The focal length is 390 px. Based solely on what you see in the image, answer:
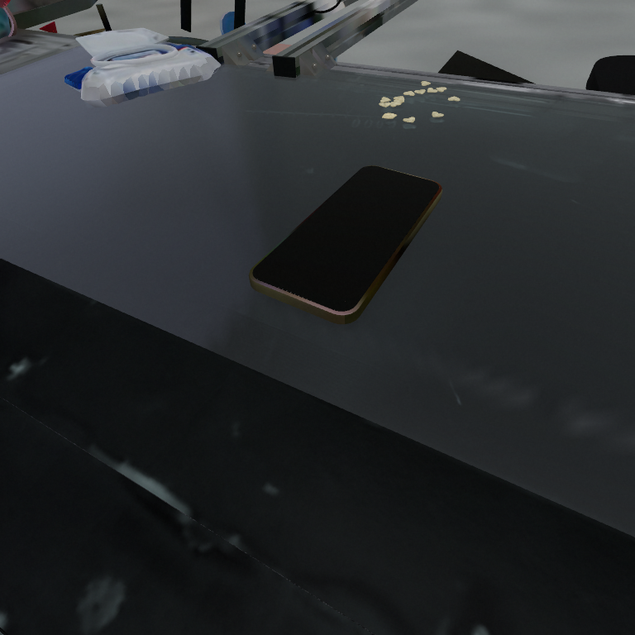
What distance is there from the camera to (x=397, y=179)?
0.977ft

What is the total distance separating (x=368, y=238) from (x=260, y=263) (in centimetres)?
7.1

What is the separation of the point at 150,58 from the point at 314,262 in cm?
40.0

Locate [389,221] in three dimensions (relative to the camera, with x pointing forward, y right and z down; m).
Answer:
(0.263, 0.048, -0.064)

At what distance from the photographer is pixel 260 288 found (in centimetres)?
23.3

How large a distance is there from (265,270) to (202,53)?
0.409m

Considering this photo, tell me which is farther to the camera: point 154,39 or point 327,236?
point 154,39

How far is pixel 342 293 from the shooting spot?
0.727 ft

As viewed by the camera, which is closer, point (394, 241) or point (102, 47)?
point (394, 241)

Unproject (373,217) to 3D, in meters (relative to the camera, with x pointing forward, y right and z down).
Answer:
(0.267, 0.038, -0.067)

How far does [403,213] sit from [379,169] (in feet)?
0.199

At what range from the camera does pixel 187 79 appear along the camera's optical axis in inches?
18.76

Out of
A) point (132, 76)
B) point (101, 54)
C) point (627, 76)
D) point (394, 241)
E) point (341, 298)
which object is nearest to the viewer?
point (341, 298)

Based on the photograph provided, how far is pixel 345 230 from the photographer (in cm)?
25.9

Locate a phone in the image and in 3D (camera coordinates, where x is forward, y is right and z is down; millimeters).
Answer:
[346, 255], at (242, 18, -38)

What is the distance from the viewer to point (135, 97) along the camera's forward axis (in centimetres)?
46.3

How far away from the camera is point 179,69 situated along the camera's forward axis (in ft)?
1.538

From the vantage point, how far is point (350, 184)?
29.6cm
